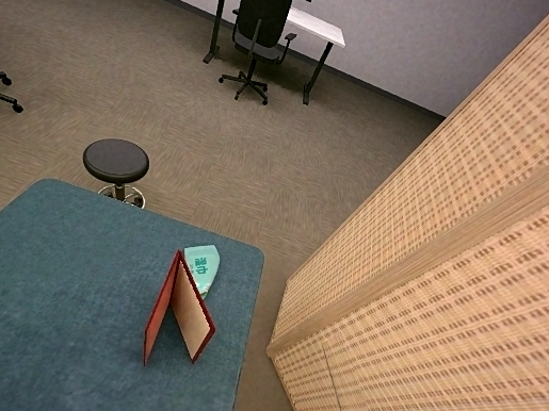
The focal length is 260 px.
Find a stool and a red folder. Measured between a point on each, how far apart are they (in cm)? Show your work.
Stool: at (107, 164), depth ≈ 123.5 cm
Red folder: at (182, 296), depth ≈ 52.6 cm
Difference in the image plane ≈ 69.5 cm
Depth difference = 123.5 − 52.6 = 70.9 cm
Straight-line distance = √(difference in the image plane² + depth difference²) = √(69.5² + 70.9²) = 99.3 cm
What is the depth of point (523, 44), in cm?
64.7
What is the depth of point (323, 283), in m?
1.130
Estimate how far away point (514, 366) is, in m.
0.518
